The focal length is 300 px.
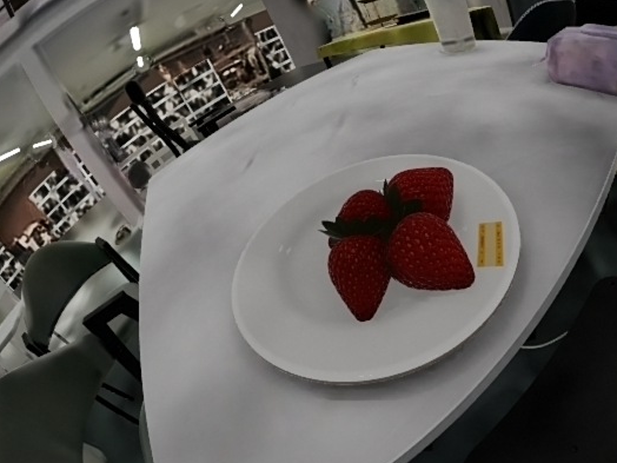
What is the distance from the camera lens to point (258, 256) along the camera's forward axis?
17.8 cm

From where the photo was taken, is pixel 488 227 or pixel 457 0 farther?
pixel 457 0

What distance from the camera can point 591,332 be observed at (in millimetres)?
355

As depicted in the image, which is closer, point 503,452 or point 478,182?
point 478,182

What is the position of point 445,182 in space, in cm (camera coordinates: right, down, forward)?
(6.6, -2.4, 13.3)

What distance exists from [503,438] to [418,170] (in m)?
0.480

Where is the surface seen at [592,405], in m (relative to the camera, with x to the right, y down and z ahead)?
(0.470, 0.282, 0.269)

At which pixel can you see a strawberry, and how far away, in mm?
(353, 266), 117 mm

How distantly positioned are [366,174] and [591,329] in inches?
22.13

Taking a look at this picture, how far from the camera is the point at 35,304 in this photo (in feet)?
2.737

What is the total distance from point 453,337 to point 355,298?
4.3cm

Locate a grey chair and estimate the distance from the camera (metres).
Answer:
(42,399), 0.369 metres

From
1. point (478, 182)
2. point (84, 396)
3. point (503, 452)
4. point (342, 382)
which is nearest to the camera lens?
point (342, 382)

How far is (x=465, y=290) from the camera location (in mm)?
103

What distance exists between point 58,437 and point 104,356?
8.87 inches

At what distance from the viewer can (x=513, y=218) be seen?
0.113m

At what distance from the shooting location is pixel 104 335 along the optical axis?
0.527m

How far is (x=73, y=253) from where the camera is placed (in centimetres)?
99.2

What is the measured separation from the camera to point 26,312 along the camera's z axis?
2.525ft
